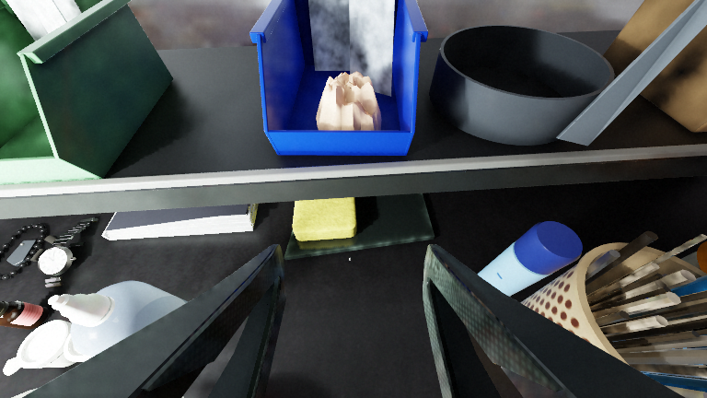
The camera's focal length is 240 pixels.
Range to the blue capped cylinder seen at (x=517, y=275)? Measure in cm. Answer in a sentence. The depth at the blue capped cylinder seen at (x=517, y=275) is 22.1 cm.
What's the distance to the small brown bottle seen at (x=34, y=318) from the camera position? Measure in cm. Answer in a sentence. From the viewpoint of this photo, the small brown bottle seen at (x=34, y=318) is 28.5 cm away.
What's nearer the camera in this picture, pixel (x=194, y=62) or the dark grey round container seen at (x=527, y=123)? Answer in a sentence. Weighing pixel (x=194, y=62) against the dark grey round container seen at (x=527, y=123) for camera distance, the nearer is the dark grey round container seen at (x=527, y=123).
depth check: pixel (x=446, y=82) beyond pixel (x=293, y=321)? No.
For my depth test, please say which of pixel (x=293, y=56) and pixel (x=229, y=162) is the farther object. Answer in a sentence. As for pixel (x=293, y=56) and pixel (x=229, y=162), the farther away is pixel (x=293, y=56).
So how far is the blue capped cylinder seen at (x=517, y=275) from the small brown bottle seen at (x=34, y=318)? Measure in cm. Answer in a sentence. Taking depth into account, the blue capped cylinder seen at (x=517, y=275) and the small brown bottle seen at (x=34, y=318) are 52.9 cm apart.
